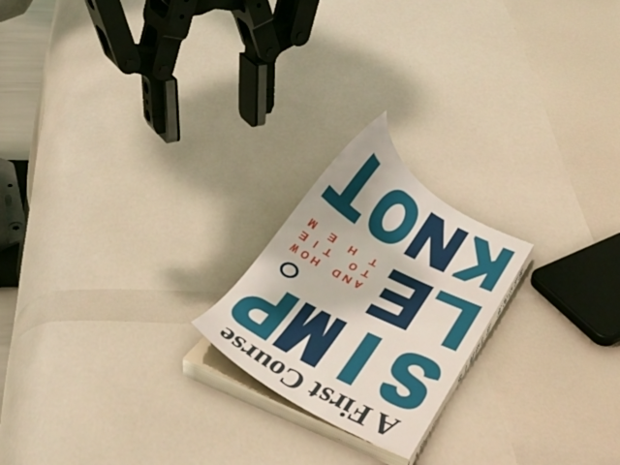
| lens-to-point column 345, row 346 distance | 71.4 centimetres. |
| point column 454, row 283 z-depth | 76.3 centimetres. |
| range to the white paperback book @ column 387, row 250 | 77.6 centimetres. |
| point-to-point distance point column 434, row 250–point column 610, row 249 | 12.1 centimetres. |
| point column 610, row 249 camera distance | 80.9 centimetres. |
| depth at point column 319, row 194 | 78.1 centimetres. |
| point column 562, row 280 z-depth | 78.3 centimetres. |
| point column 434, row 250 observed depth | 78.3 centimetres. |
